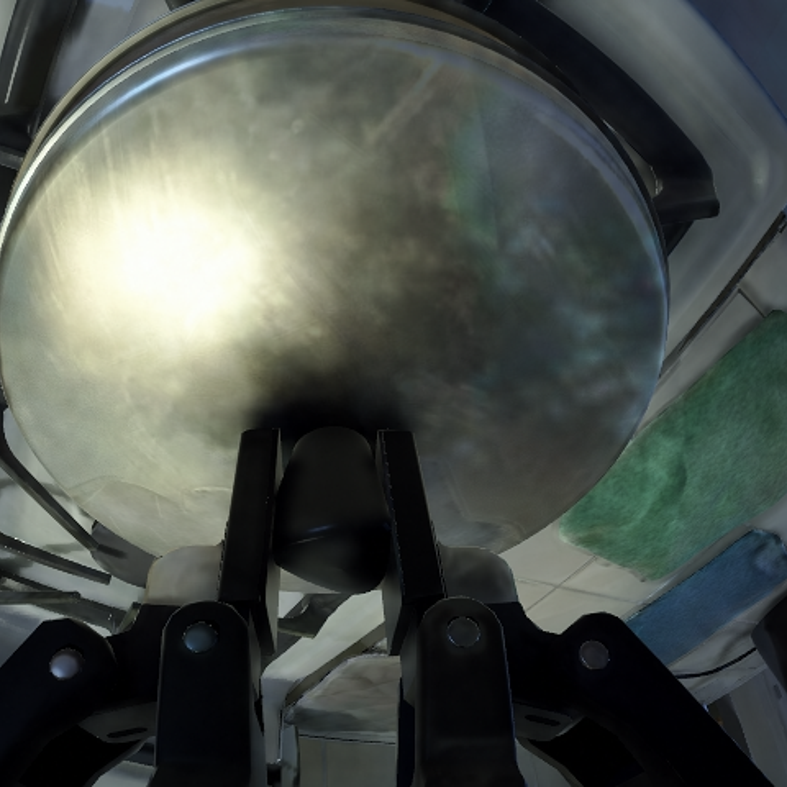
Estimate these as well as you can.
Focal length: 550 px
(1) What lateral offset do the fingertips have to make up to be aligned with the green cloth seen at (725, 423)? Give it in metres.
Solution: 0.225 m to the right
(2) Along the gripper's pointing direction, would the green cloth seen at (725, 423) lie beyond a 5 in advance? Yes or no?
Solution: no
